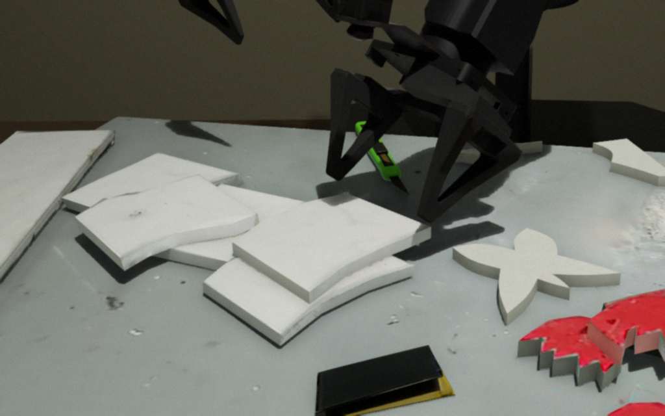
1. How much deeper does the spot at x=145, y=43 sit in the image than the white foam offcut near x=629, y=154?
165.1 cm
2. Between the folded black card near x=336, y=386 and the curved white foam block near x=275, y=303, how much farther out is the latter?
7.0 cm
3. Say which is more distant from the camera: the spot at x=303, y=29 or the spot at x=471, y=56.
the spot at x=303, y=29
